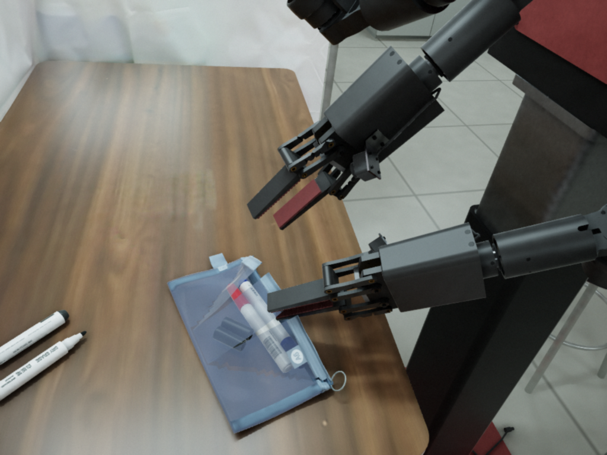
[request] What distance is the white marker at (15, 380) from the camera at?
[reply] 0.508 m
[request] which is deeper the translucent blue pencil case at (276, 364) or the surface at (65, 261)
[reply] the surface at (65, 261)
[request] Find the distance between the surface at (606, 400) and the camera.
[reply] 1.458 m
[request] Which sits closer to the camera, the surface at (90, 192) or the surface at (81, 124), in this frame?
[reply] the surface at (90, 192)
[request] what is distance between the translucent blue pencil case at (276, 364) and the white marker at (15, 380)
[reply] 0.274 m
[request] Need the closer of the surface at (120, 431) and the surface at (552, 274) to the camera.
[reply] the surface at (120, 431)
